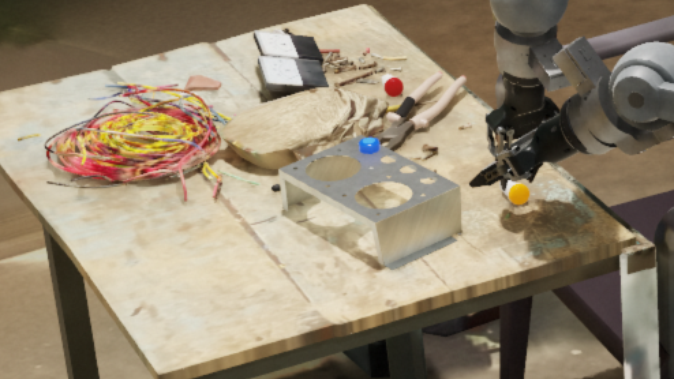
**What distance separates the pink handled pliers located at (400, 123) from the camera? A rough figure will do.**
around 10 ft

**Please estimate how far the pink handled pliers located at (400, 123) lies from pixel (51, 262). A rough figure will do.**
around 2 ft

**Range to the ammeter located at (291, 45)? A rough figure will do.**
around 11 ft

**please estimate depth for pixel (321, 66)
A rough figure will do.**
around 11 ft

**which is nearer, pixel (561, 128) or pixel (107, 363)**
pixel (561, 128)

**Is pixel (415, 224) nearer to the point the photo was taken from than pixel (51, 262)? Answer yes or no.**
yes

